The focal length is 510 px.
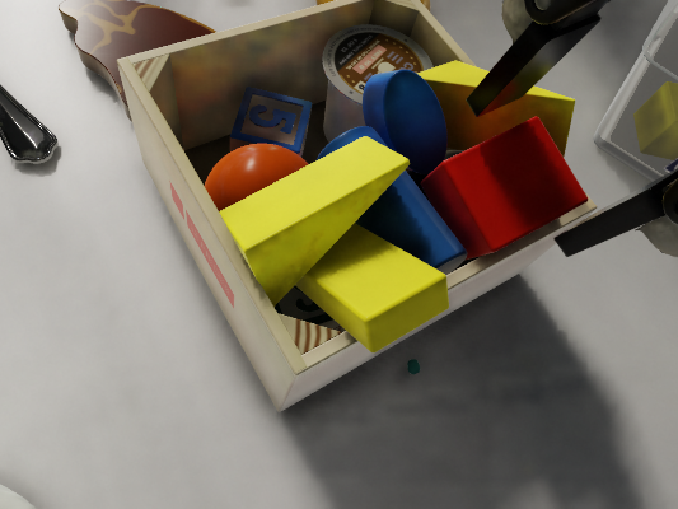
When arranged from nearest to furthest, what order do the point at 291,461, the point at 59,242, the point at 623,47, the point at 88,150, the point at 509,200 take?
the point at 509,200, the point at 291,461, the point at 59,242, the point at 88,150, the point at 623,47

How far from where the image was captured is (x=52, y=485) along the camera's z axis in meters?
0.176

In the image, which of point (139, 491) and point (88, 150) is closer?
point (139, 491)

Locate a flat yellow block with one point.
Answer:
[383, 279]

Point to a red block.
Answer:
(536, 181)

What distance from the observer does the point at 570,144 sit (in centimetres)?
29.3

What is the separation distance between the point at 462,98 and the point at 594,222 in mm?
82

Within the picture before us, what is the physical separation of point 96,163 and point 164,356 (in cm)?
9.8

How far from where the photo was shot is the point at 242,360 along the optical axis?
0.206 meters

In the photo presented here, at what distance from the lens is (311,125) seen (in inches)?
10.23

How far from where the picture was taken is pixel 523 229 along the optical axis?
16.5 centimetres

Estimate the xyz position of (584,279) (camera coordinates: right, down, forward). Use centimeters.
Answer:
(12.0, 1.2, 25.3)

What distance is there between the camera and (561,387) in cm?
22.6

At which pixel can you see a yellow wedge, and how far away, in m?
[291,225], 0.152 m

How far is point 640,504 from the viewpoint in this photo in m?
0.209

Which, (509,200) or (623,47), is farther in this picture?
(623,47)

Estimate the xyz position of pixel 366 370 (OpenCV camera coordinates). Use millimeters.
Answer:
(12, 49, 214)

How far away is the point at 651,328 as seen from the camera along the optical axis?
0.248 metres

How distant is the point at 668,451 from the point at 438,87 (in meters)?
0.182

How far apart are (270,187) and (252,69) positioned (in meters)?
0.075

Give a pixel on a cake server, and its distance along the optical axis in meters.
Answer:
(34, 135), 0.230 meters
